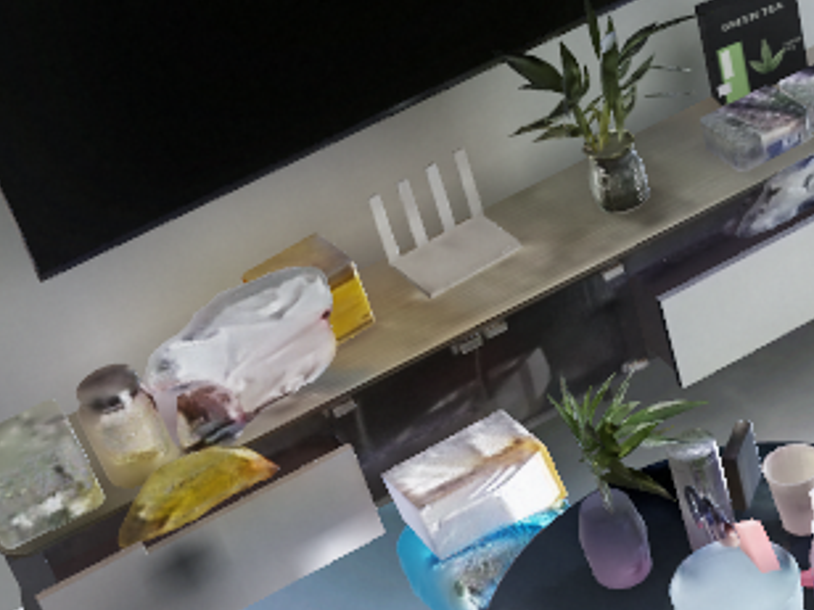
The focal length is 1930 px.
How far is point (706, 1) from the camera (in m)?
3.632
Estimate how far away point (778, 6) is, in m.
3.631
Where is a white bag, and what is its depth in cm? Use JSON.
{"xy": [281, 339], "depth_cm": 326.4}
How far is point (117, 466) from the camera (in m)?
3.258
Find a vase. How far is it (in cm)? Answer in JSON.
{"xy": [625, 186], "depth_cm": 348.6}
